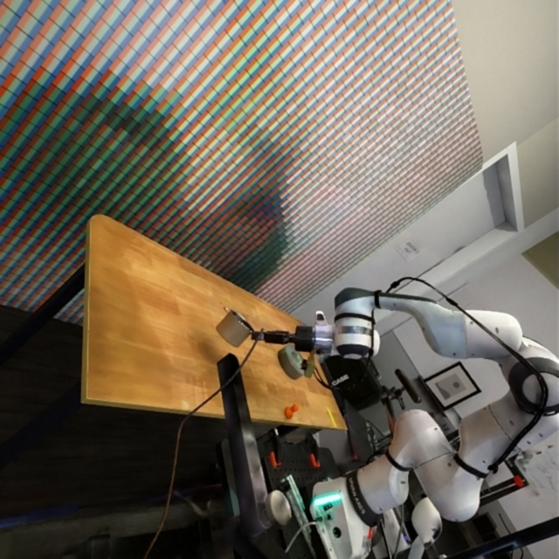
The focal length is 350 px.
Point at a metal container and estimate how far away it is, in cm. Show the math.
Pixel: (233, 320)
Edge pixels: (223, 318), (245, 340)
Size in the image = sqrt((245 - 223)^2 + (340 - 318)^2) = 31 px
Actual size ≈ 8.8 cm
Depth = focal length * actual size / size in the image = 350 * 8.8 / 31 = 99.4 cm
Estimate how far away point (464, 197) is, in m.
2.306
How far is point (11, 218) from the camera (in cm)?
117.3
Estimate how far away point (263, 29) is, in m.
1.050
